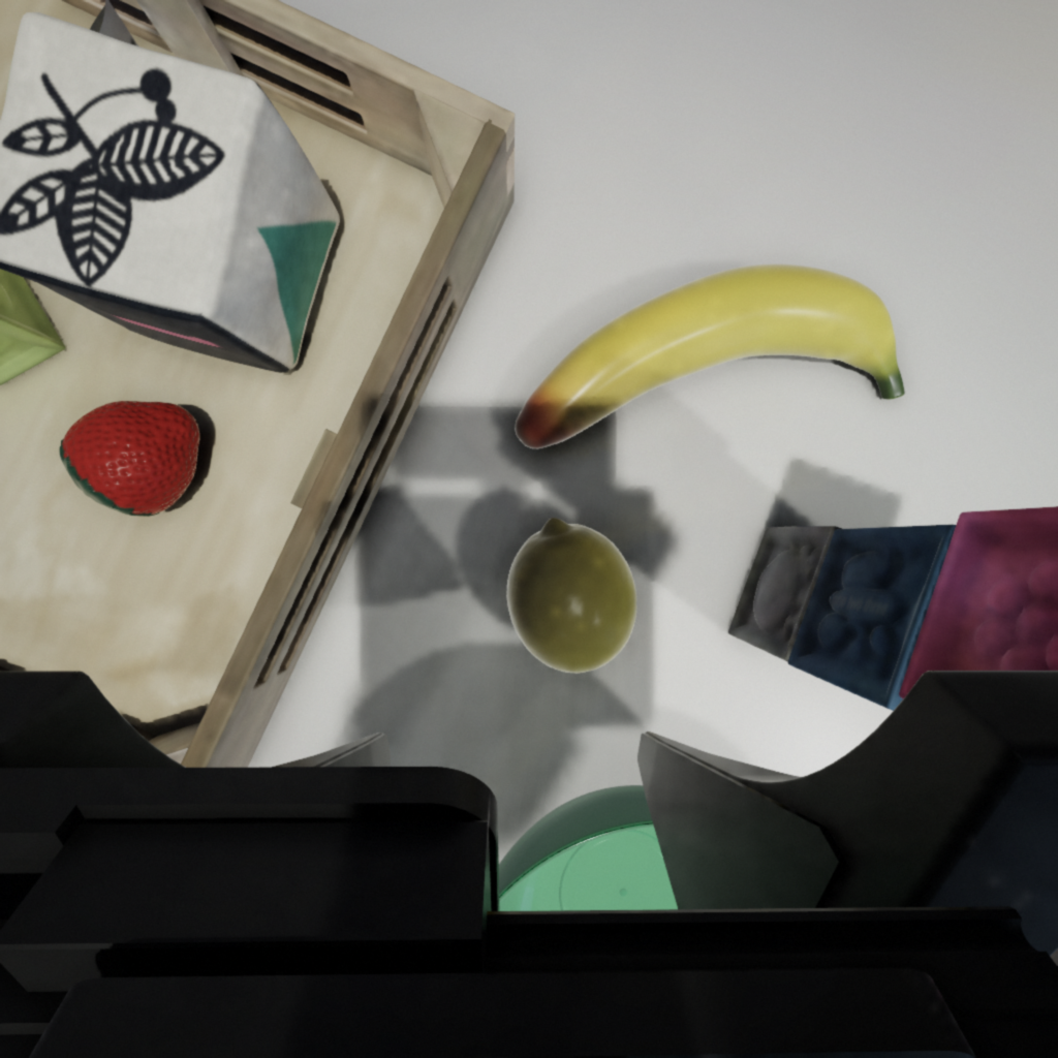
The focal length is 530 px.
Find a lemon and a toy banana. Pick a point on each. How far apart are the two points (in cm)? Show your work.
Lemon: at (594, 600), depth ≈ 19.7 cm
Toy banana: at (711, 322), depth ≈ 21.5 cm
Difference across the image ≈ 12.0 cm
Depth difference = 21.5 - 19.7 = 1.8 cm
Total distance = √(difference across the image² + depth difference²) = √(12.0² + 1.8²) = 12.1 cm
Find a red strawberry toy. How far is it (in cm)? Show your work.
Location: (133, 464)
Edges: (126, 514), (131, 400)
Apparent size = √((131 - 126)² + (514 - 400)²) = 114 px
Real size ≈ 4.5 cm
Distance = focal length · real size / apparent size = 530 · 4.5 / 114 = 20.9 cm
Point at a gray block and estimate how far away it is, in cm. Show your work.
Location: (771, 573)
Edges: (756, 646), (804, 526)
Apparent size = √((804 - 756)² + (646 - 526)²) = 129 px
Real size ≈ 5.3 cm
Distance = focal length · real size / apparent size = 530 · 5.3 / 129 = 21.8 cm
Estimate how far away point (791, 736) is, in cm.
25.1
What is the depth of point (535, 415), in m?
0.224
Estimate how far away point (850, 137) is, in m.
0.257
